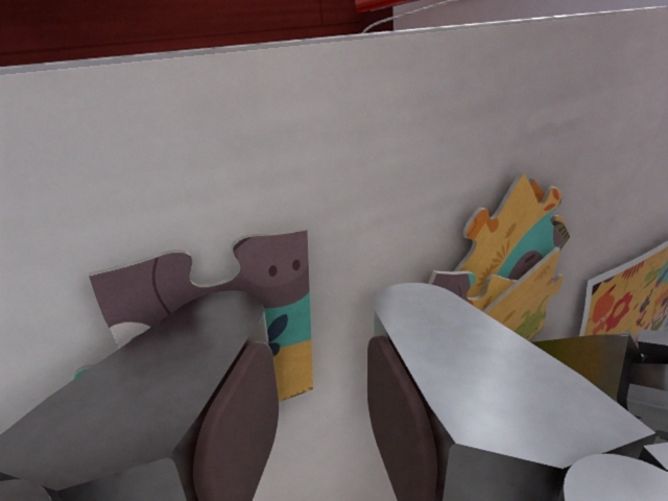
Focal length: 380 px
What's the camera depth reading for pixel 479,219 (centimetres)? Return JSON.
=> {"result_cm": 13.6}
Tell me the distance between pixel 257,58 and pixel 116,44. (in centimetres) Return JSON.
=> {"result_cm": 71.7}
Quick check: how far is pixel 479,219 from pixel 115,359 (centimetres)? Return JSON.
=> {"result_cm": 11.8}
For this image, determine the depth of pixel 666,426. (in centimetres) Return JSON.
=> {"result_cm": 12.7}
